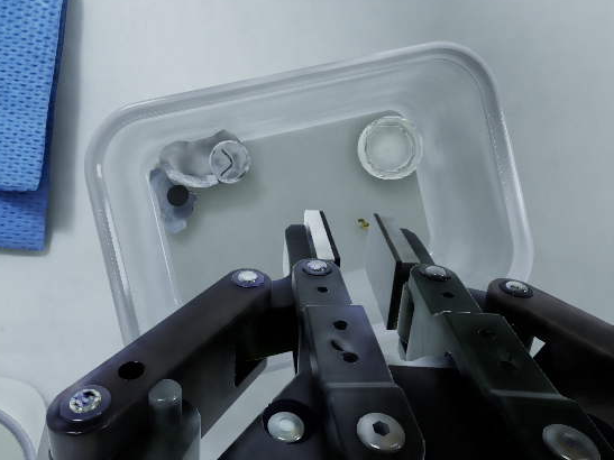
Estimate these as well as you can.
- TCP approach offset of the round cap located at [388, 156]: 8.6 cm
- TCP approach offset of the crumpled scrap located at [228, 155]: 6.7 cm
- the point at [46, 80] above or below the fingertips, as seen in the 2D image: above
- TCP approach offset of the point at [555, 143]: 10.4 cm
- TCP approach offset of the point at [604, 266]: 8.3 cm
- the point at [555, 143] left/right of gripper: right
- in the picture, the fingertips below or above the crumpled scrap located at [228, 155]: below
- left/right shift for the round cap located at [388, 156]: right 3.7 cm
